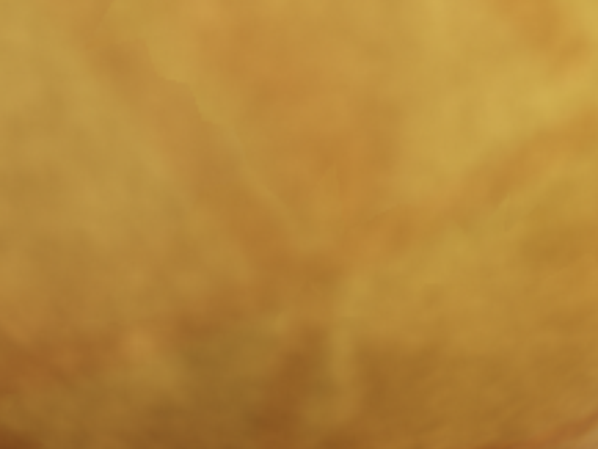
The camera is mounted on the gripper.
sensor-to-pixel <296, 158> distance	0.070 m
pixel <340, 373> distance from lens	0.078 m
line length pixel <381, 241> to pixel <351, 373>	0.009 m
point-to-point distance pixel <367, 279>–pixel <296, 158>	0.008 m
